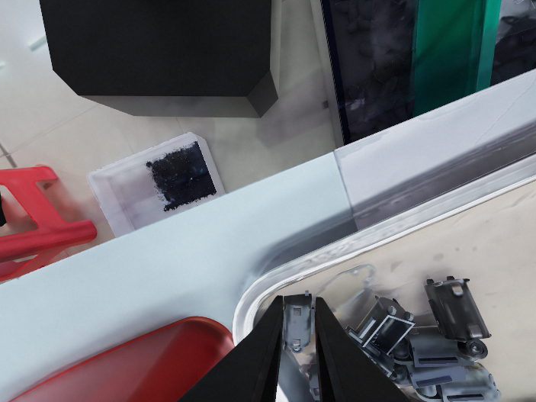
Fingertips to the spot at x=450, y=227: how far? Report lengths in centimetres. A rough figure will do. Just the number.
8
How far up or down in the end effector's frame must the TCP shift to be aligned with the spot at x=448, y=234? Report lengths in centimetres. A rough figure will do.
3 up
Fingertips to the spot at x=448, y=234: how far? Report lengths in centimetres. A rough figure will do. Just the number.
8
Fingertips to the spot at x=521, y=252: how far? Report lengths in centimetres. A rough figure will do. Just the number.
11
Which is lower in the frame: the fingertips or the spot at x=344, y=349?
the spot at x=344, y=349
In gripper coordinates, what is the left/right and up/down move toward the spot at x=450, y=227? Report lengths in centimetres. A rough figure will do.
7 right, 4 up
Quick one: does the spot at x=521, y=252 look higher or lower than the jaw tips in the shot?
higher
